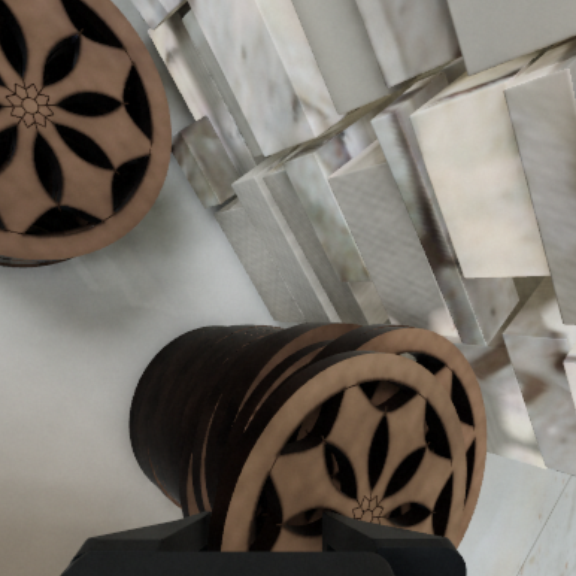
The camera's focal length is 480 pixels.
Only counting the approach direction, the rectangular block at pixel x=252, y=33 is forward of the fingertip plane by 7 cm.
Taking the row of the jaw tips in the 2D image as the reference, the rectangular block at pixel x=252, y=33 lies above it.
